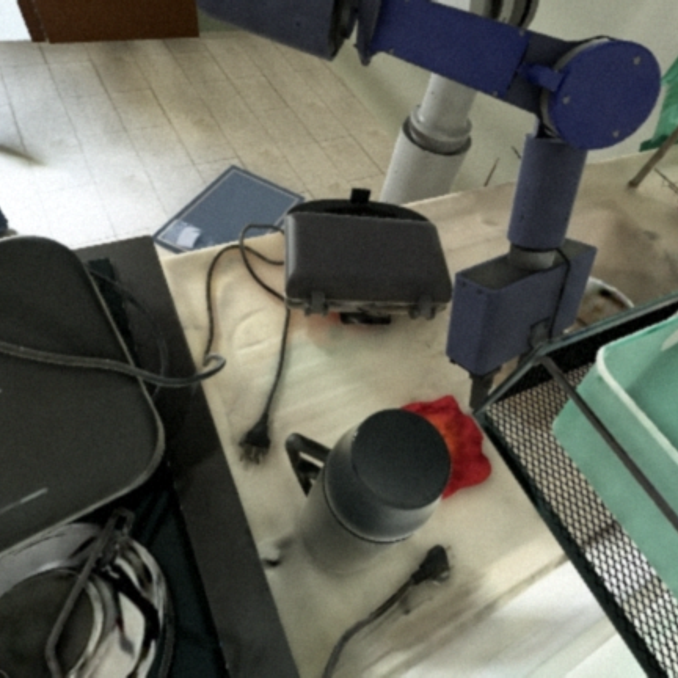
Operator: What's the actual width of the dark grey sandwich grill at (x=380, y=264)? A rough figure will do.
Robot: My estimate is 22 centimeters.
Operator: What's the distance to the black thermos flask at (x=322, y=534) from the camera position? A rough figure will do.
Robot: The depth is 35 centimeters.
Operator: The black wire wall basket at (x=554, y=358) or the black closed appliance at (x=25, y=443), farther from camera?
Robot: The black closed appliance is further away.
